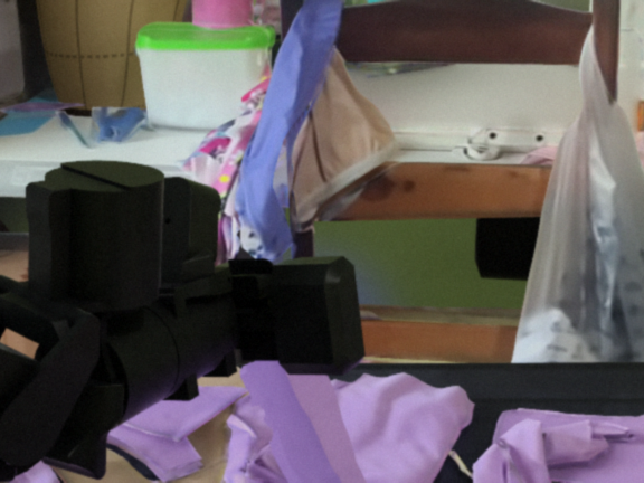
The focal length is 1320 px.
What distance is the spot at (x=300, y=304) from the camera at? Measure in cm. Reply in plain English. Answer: The z-distance from the camera to the spot at (x=300, y=304) is 70.2 centimetres.
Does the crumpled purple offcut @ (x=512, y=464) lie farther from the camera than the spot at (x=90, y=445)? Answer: yes
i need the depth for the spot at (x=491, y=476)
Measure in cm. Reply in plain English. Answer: The spot at (x=491, y=476) lies at roughly 92.4 centimetres from the camera.
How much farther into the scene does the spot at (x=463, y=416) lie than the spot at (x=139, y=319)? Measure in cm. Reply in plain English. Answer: The camera's distance to the spot at (x=463, y=416) is greater than its distance to the spot at (x=139, y=319) by 34.3 centimetres.
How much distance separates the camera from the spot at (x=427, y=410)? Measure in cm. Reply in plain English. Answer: The camera is separated from the spot at (x=427, y=410) by 100.0 centimetres.
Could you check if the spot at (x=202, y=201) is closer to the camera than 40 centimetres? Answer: no
